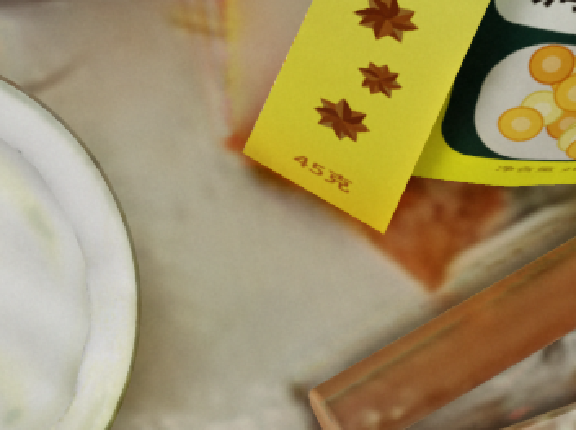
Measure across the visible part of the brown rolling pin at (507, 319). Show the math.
Physical size ~ 2.9 cm
Opposite edges: (488, 286), (528, 356)
Size in pixels = sqrt((528 - 488)**2 + (356 - 286)**2) = 81 px
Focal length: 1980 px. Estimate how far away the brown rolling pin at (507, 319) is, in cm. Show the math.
Depth = focal length * physical size / size in pixels = 1980 * 2.9 / 81 = 70.9 cm
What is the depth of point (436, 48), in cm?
67.4
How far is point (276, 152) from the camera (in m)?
0.725
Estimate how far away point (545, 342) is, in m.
0.724
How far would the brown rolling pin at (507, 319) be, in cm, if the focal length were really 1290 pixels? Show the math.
Depth = focal length * physical size / size in pixels = 1290 * 2.9 / 81 = 46.2 cm
